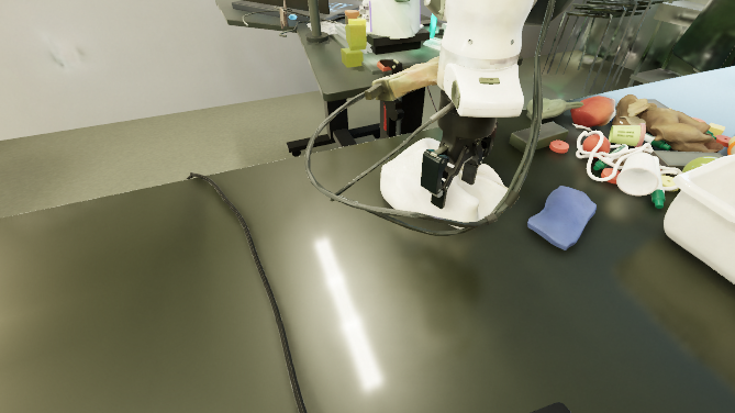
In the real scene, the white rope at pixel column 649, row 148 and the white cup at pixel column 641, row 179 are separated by one hundred millimetres, point to point.
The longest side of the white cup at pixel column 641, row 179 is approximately seventy-six millimetres.
